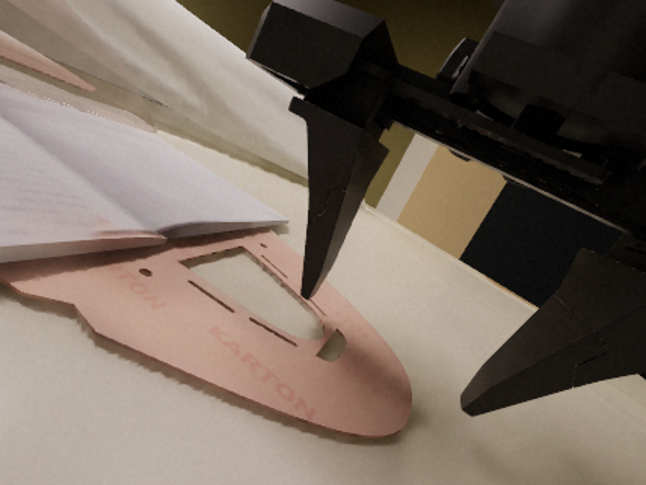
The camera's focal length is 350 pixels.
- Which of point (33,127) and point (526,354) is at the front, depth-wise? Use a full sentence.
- Looking at point (33,127) and point (526,354), the camera sits closer to point (526,354).
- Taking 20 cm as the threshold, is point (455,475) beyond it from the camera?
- No
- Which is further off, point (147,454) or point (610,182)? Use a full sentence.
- Depth comparison of point (147,454) and point (610,182): the farther is point (610,182).
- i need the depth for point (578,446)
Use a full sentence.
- Measured from the camera, point (578,446) is 20.4 cm away.
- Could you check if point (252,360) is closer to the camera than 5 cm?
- No
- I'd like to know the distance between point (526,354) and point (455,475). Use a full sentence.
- The actual distance between point (526,354) and point (455,475) is close to 4.5 cm.
